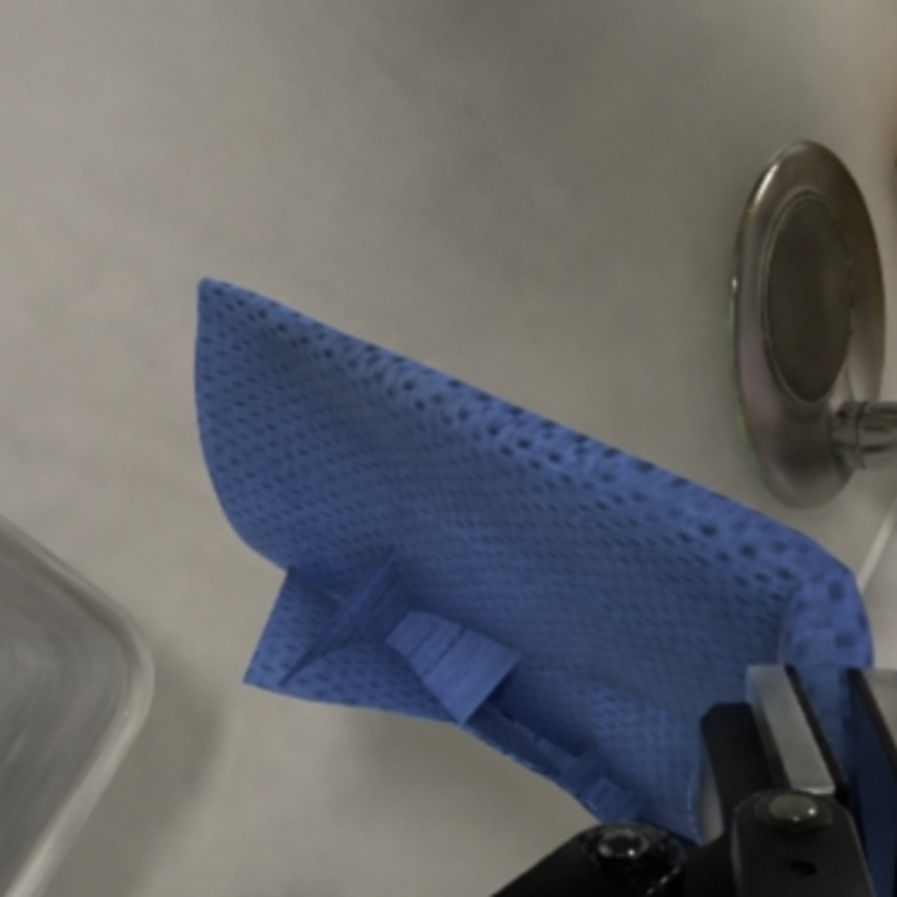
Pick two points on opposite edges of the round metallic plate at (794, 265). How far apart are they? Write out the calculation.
Physical size ≈ 11.6 cm
Edges: (809, 202), (809, 401)
Apparent size = 401 - 202 = 199 px
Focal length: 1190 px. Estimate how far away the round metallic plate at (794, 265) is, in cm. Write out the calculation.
Depth = focal length * physical size / apparent size = 1190 * 11.6 / 199 = 69.4 cm
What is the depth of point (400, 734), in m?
0.47
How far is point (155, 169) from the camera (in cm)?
36.2
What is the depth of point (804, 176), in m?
0.71
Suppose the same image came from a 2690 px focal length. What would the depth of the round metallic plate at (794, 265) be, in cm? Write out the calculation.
Depth = focal length * physical size / apparent size = 2690 * 11.6 / 199 = 156.8 cm
